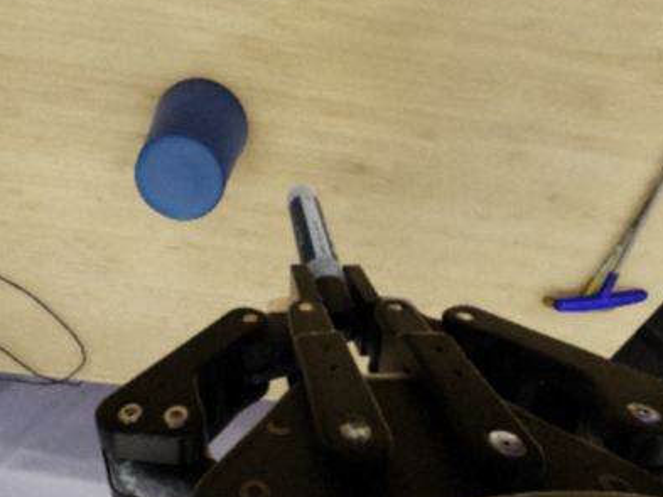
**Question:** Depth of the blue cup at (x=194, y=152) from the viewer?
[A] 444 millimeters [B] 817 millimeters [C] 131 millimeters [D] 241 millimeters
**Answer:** [D] 241 millimeters

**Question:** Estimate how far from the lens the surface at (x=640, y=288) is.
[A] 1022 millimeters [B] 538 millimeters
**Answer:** [B] 538 millimeters

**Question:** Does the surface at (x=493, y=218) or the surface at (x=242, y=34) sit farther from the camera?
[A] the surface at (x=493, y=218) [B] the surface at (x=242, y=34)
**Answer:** [A] the surface at (x=493, y=218)

